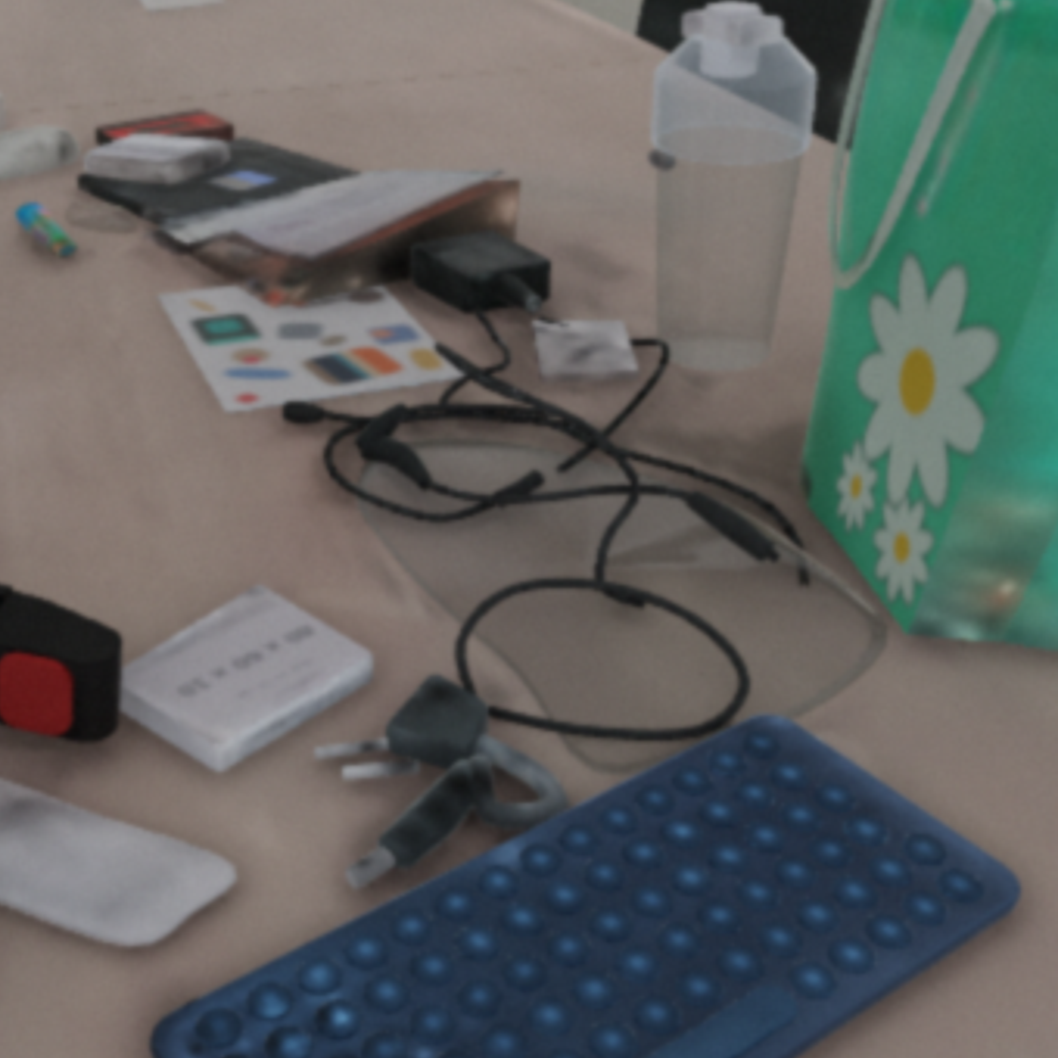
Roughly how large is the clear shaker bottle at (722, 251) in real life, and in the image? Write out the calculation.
Actual size: about 12.4 cm
Opposite edges: (720, 370), (724, 165)
Apparent size = sqrt((724 - 720)^2 + (370 - 165)^2) = 205 px
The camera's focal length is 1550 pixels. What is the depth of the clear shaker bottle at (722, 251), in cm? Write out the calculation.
Depth = focal length * actual size / apparent size = 1550 * 12.4 / 205 = 93.8 cm
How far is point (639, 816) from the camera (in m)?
0.54
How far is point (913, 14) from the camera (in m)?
0.67
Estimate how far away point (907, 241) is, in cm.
66.9
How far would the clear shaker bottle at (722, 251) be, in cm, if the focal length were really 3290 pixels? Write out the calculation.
Depth = focal length * actual size / apparent size = 3290 * 12.4 / 205 = 199.0 cm
